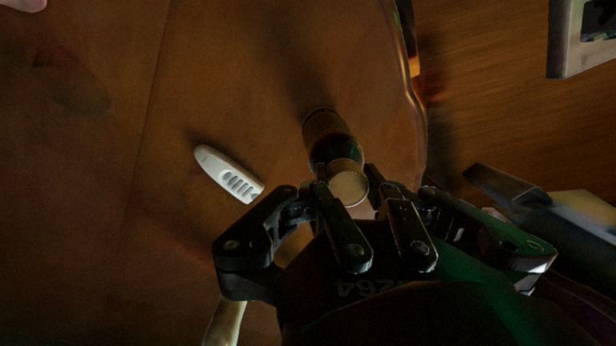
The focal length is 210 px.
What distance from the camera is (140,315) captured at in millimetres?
542

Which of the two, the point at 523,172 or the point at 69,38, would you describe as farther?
the point at 523,172

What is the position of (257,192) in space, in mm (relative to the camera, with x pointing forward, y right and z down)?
(377, -91, 36)

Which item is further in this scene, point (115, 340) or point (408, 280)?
point (115, 340)

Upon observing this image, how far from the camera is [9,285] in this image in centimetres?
48.1

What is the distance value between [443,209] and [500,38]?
1352 mm

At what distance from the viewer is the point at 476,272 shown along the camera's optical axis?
0.07 metres

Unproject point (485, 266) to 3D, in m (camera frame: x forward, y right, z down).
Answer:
(0.076, 0.066, 0.034)

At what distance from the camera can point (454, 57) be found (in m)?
0.99

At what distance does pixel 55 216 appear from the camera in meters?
0.41

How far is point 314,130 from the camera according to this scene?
0.754 feet

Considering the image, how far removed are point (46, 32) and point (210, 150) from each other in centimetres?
25.7

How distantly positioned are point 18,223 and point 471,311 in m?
0.71

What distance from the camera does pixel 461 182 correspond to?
1.28 meters

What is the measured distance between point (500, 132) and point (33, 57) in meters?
1.70

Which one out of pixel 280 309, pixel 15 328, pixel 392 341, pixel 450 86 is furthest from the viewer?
pixel 450 86

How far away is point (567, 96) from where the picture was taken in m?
1.08
